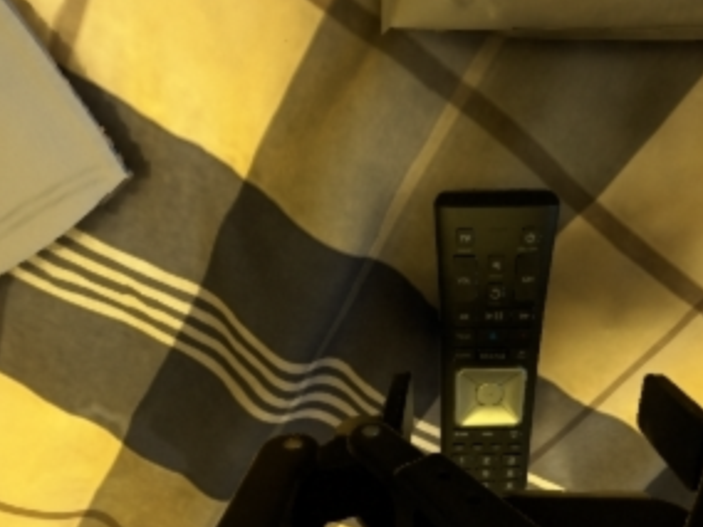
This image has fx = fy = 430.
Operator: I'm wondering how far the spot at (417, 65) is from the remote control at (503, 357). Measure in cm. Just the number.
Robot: 12.4
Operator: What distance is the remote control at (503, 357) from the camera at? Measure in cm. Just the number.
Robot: 18.4
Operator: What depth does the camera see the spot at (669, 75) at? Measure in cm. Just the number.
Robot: 16.6
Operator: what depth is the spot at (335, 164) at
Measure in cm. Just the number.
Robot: 18.5
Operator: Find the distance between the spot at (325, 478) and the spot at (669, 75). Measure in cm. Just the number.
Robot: 19.8
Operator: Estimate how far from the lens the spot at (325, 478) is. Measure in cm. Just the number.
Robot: 10.1
